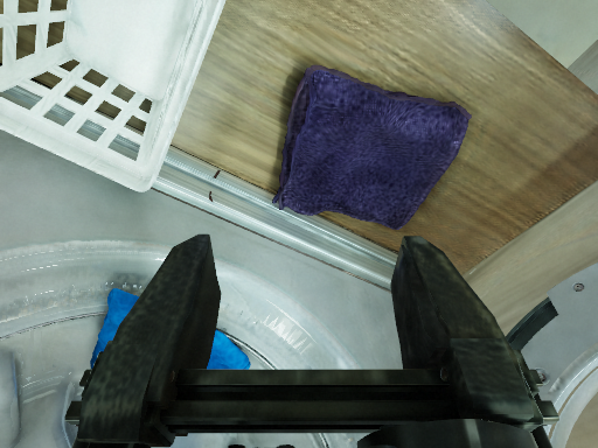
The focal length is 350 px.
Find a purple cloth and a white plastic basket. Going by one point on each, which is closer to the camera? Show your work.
Purple cloth: pixel (354, 166), depth: about 24.2 cm
White plastic basket: pixel (155, 62), depth: about 21.1 cm
Compare the depths: 21.1 < 24.2
Answer: white plastic basket
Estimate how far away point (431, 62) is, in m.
0.203
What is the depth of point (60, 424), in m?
0.211
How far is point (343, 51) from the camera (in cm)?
20.2
